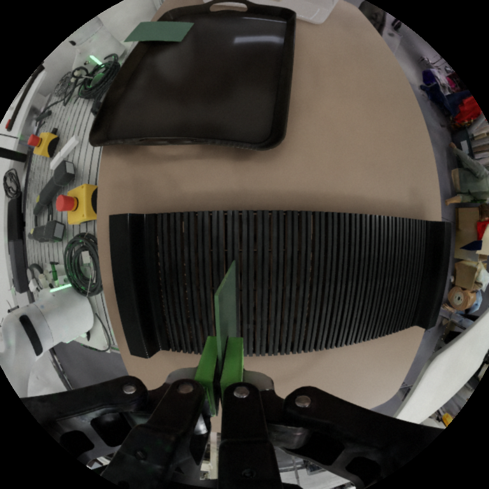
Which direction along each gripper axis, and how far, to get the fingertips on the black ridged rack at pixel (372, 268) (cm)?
17.0 cm to the right, 2.6 cm up and 10.7 cm forward.
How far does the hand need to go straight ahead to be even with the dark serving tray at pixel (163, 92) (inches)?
4.4 in.
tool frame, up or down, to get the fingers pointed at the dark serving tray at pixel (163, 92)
Up.
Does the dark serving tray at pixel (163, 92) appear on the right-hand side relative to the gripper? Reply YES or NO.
NO.
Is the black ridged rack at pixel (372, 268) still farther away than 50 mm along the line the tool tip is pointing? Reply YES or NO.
YES.
